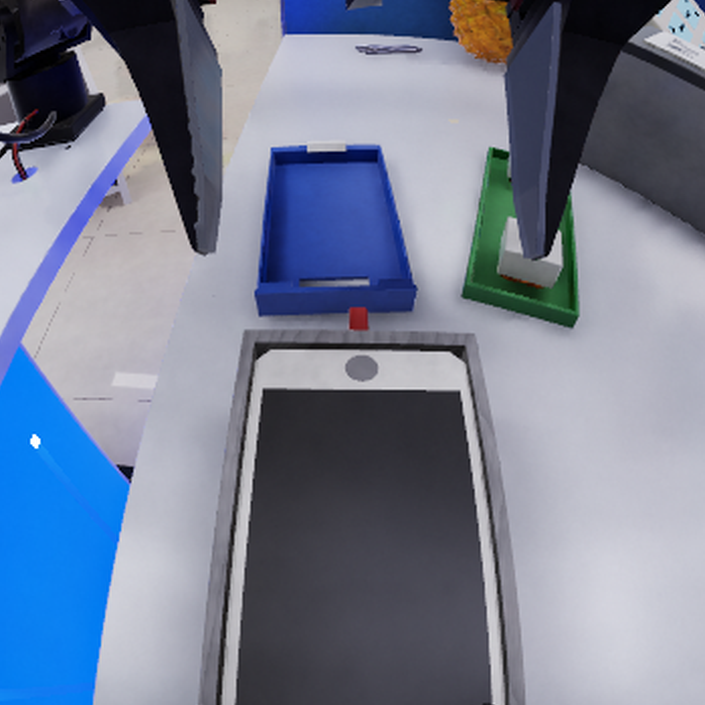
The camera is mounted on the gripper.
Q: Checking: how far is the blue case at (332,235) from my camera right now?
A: 232 mm
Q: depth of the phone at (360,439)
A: 119 mm
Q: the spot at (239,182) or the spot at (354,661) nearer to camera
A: the spot at (354,661)
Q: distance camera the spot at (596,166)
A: 291 mm
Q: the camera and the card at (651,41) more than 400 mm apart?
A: no
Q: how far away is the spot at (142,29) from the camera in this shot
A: 90 mm
